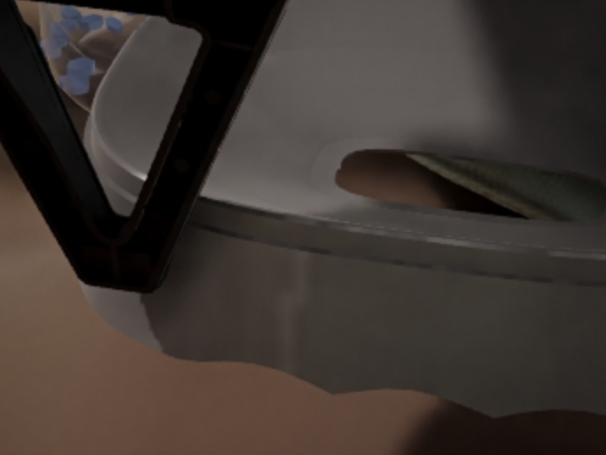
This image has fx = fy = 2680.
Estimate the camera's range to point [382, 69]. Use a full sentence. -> In camera coordinates, point [382, 69] has a depth of 504 millimetres.
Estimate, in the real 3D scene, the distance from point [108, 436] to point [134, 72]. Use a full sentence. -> In the real scene, point [108, 436] and point [134, 72] are separated by 92 millimetres, point to point.
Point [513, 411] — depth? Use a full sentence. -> From the viewpoint of this photo, point [513, 411] is 447 millimetres away.
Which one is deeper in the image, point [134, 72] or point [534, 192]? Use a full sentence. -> Looking at point [534, 192] and point [134, 72], the one further back is point [534, 192].
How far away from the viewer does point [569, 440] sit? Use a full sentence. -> The estimated depth of point [569, 440] from the camera is 547 millimetres.
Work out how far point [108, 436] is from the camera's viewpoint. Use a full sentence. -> Relative to the camera, point [108, 436] sits at a depth of 545 millimetres.
